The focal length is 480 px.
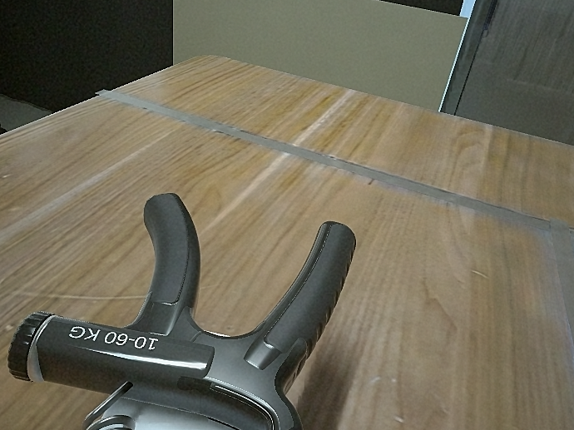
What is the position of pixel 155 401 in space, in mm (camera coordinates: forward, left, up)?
(156, 43, -60)

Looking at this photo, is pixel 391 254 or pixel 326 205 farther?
pixel 326 205

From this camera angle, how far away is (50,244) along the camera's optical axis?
30.0 cm

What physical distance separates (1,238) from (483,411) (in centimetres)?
29.3

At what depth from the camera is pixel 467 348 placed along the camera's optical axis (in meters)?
0.273

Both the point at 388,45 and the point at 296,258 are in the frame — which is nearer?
the point at 296,258

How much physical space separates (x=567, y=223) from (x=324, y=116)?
0.864ft

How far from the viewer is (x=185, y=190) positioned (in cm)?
37.4

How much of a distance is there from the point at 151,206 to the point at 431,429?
167 millimetres

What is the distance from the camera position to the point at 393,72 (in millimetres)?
1699

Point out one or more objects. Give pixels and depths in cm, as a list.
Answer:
- black grip strengthener (260,365): 15.8 cm

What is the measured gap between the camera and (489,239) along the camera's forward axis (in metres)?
0.372

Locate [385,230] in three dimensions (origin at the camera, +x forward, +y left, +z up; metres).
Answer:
(0.363, -0.074, -0.012)

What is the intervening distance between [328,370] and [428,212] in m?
0.192

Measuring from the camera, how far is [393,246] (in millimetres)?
347

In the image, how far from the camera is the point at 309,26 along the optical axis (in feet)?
5.662

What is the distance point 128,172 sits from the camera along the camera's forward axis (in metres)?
0.384

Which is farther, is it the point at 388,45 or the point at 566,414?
the point at 388,45
